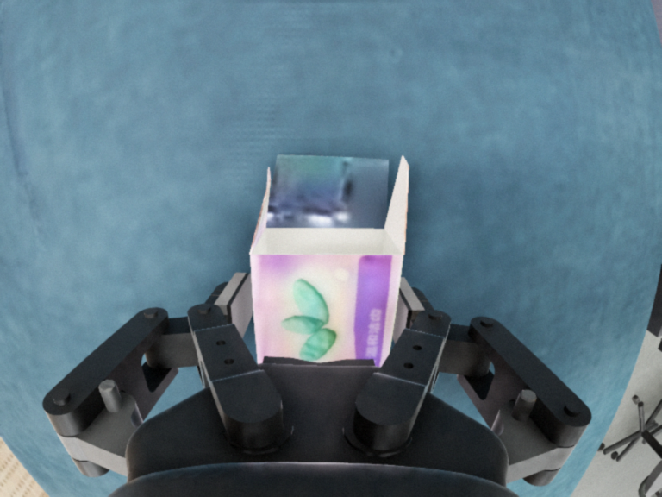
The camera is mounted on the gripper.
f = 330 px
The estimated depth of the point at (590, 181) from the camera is 16 centimetres.
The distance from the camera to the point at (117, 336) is 9 centimetres.
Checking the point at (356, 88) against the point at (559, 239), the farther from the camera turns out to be the point at (559, 239).
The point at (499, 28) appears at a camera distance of 13 centimetres.
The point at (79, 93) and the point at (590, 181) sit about 30 centimetres from each other.
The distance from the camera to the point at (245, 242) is 16 centimetres.
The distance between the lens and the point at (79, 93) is 13 centimetres.
